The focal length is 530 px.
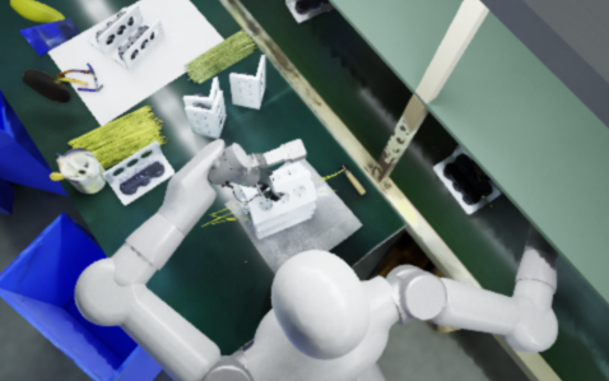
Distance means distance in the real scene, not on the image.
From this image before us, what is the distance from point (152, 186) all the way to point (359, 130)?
0.674 metres

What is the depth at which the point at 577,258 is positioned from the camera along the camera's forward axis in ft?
3.464

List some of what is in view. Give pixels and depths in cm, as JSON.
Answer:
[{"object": "round holder", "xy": [74, 166], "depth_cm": 148.0}, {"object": "post", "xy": [390, 159], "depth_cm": 146.1}, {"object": "white shell", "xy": [112, 31], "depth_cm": 168.4}, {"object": "white paper sheet", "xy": [185, 33], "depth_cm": 178.1}]

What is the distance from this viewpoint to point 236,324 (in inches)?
58.56

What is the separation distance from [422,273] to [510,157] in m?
0.307

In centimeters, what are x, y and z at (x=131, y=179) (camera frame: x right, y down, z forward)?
(-51.7, -3.4, 157.5)

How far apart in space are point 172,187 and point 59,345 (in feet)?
2.826

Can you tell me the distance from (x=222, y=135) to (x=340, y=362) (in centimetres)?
87.4

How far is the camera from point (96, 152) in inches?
62.81

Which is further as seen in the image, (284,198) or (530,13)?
(284,198)

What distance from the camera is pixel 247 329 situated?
58.47 inches

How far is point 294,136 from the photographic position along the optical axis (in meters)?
1.687

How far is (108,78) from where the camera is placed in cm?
170.8

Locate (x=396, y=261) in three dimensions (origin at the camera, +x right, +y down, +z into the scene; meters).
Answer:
(0.344, 0.267, 1.987)

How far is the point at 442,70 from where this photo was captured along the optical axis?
1.031 m

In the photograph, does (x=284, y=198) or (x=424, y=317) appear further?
(x=284, y=198)

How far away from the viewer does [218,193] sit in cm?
160.9

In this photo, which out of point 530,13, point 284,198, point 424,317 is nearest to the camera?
point 530,13
